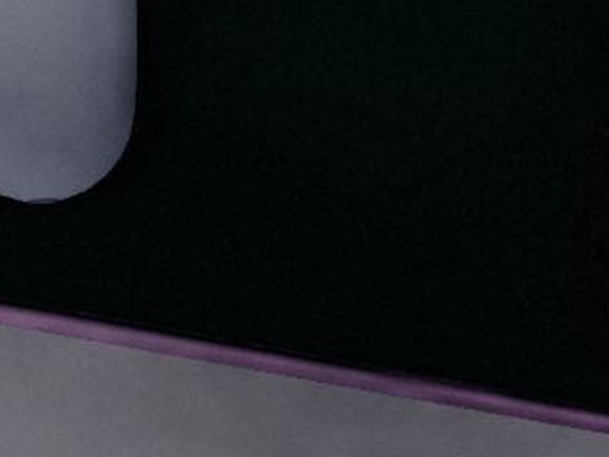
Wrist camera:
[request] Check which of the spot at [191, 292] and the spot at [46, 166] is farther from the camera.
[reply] the spot at [191, 292]
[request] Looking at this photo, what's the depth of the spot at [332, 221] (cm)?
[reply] 18.8 cm
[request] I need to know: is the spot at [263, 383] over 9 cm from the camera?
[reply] yes
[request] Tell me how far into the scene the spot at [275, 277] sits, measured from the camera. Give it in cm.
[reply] 18.4 cm
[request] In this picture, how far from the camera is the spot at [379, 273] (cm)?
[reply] 19.0 cm
